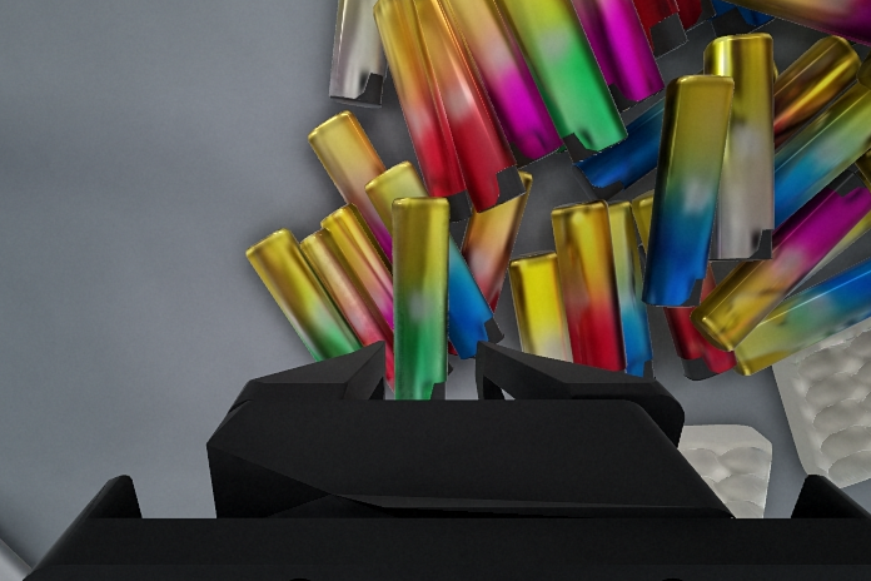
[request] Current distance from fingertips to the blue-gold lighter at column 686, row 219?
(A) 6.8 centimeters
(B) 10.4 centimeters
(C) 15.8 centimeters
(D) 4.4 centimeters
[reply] B
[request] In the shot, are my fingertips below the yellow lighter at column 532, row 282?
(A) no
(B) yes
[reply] B
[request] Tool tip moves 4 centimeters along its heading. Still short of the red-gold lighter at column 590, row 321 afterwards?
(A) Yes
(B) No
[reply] B
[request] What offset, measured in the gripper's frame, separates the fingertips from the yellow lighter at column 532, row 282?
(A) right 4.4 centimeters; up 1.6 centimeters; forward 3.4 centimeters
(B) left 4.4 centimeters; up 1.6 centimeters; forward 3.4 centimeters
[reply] A
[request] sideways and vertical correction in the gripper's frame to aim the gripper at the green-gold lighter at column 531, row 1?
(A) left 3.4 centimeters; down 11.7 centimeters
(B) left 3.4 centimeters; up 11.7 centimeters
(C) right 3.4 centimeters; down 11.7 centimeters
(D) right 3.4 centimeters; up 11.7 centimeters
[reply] D
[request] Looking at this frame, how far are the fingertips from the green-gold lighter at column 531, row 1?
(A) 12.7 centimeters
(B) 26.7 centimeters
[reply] A
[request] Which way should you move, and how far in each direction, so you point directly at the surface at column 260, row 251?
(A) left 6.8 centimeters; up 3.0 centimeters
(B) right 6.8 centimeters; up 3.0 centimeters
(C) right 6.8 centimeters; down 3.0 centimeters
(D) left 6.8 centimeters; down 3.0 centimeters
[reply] A
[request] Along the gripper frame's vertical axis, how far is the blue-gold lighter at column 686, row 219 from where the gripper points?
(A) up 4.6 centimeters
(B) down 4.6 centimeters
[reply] A
